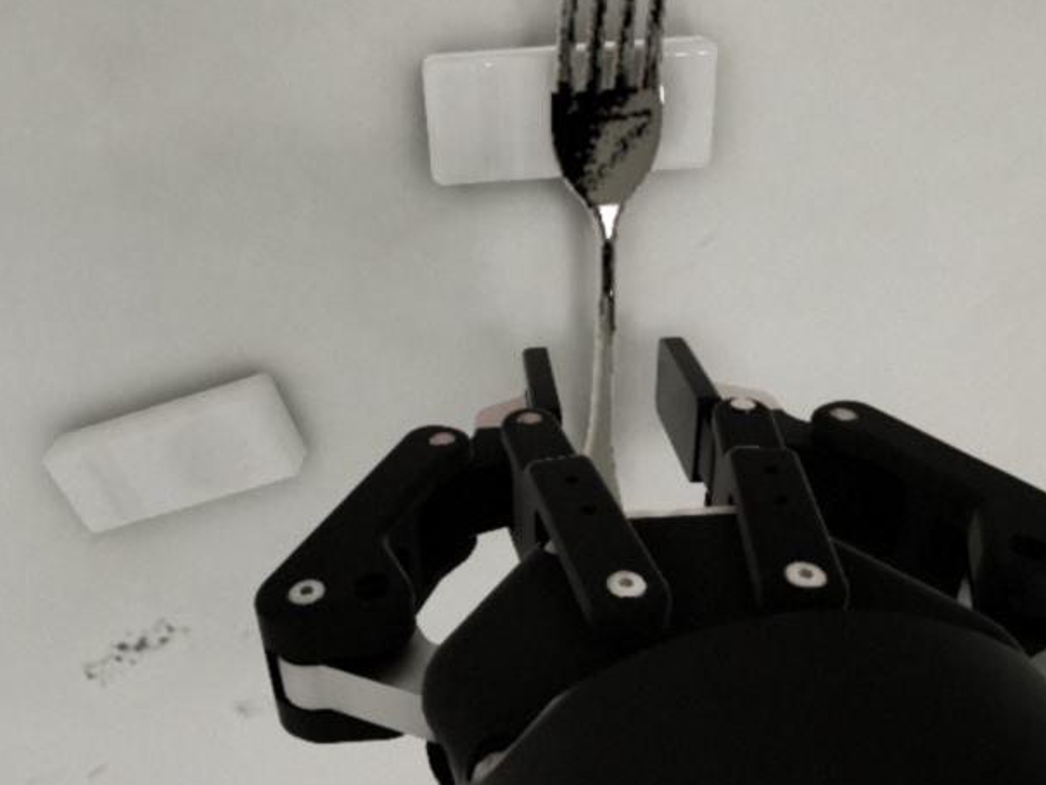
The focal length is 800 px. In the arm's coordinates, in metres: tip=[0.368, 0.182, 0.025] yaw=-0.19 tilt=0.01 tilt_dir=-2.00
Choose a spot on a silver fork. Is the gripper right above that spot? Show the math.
Silver fork: at (621, 116)
Spot straight below the gripper: (595, 360)
Error right in the picture ≈ 0.005 m
Error up in the picture ≈ 0.065 m
Picture right, in the arm's axes = (cos(yaw), sin(yaw)) = (cos(-0.19), sin(-0.19)) = (0.982, -0.189)
Picture up, in the arm's axes = (-sin(yaw), cos(yaw)) = (0.189, 0.982)
Move = error right · picture right + error up · picture up = 0.005 · (0.982, -0.189) + 0.065 · (0.189, 0.982) = (0.017, 0.063) m
Target = tip + move = (0.368, 0.182) + (0.017, 0.063) = (0.385, 0.245) m
Length of the move = √(0.017² + 0.063²) = 0.065 m
Lined up (within 0.02 m)? 0.065 ≥ 0.02, so no
